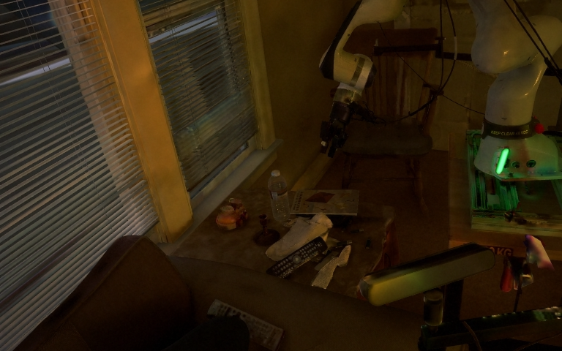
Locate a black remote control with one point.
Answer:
(277,270)

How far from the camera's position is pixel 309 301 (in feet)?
3.405

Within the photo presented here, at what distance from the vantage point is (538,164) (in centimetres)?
114.8

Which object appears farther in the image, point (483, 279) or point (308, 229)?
point (483, 279)

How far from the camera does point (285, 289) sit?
108.4 centimetres

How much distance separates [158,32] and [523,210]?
1.234 m

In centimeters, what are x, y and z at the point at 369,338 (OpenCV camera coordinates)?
(18.8, 34.7, 93.9)

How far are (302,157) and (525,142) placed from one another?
1590 millimetres

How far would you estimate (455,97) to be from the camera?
2831mm

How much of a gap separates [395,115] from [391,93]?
0.534 m

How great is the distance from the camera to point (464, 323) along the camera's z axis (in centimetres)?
51.0

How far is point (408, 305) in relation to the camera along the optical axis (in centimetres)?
191.1

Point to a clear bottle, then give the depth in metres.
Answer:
[280, 194], 1.510 metres

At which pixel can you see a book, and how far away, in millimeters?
(342, 205), 1518 millimeters

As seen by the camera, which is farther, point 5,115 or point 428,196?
point 428,196

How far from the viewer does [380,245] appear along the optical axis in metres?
1.400

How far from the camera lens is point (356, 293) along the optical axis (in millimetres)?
1236

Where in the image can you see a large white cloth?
(303,227)

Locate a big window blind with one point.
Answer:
[34,322]

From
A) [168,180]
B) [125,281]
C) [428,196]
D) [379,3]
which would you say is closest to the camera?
[125,281]

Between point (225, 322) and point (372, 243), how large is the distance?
678 mm

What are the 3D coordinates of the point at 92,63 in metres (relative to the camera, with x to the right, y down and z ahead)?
(-0.517, -0.308, 1.209)
